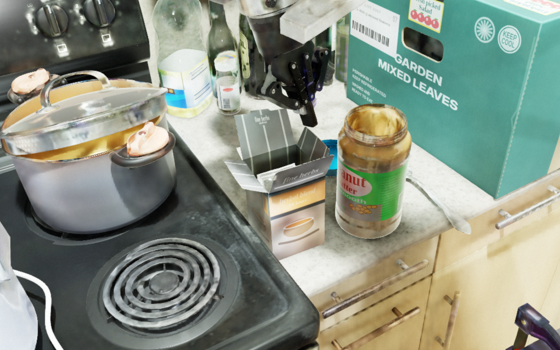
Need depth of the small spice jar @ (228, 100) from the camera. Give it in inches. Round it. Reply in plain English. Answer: About 43 inches from the camera.
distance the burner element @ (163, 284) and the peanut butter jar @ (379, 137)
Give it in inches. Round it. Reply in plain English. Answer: They're about 13 inches apart.
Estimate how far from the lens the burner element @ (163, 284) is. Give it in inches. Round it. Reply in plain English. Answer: About 26 inches.
